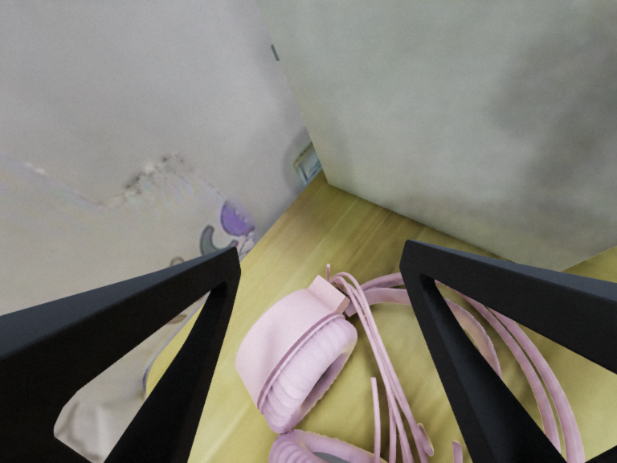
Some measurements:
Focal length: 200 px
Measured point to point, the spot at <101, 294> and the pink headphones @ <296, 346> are 11.4 cm apart.
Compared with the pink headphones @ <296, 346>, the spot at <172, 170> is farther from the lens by 5.2 cm.
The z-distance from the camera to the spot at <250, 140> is 23.0 cm.
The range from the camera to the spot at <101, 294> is 3.6 cm.
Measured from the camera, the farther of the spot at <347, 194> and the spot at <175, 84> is the spot at <347, 194>.
